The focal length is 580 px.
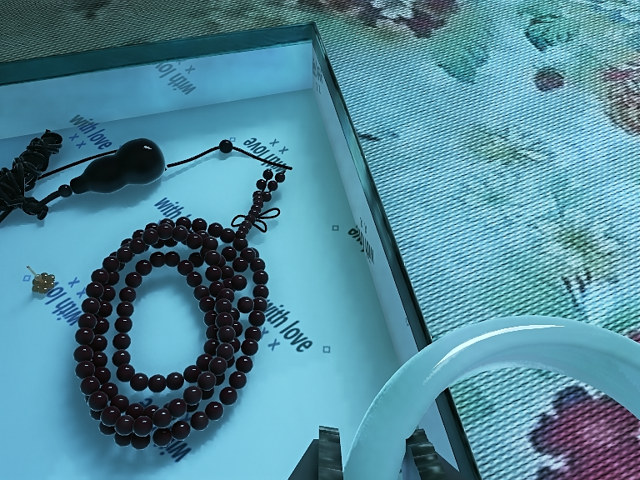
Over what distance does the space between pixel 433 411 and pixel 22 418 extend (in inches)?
4.94

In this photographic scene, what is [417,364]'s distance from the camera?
93 millimetres

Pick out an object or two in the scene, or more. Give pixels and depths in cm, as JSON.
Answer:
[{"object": "pale jade bangle", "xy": [417, 387], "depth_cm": 8.9}, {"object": "stud earring", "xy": [47, 282], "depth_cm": 20.2}, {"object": "black cord pendant", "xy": [142, 169], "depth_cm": 21.7}, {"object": "dark red bead strand", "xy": [227, 327], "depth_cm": 18.3}]

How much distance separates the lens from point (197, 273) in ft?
0.649

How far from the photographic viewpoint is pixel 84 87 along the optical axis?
23.0 centimetres

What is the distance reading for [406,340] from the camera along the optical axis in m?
0.174

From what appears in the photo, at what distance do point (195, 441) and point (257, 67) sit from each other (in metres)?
0.148

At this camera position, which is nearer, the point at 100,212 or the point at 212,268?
the point at 212,268

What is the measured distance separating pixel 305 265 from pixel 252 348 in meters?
0.038

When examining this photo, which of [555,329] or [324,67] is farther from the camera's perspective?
[324,67]

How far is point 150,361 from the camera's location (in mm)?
188

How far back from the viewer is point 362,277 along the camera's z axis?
0.671ft

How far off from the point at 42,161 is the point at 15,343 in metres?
0.074

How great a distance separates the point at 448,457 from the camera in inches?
6.02

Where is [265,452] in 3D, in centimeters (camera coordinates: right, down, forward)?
(-1.6, 6.4, 17.3)

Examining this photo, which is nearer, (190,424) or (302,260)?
(190,424)

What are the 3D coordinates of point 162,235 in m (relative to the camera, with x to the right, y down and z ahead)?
(-0.054, -0.002, 0.196)

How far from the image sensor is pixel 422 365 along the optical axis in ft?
0.303
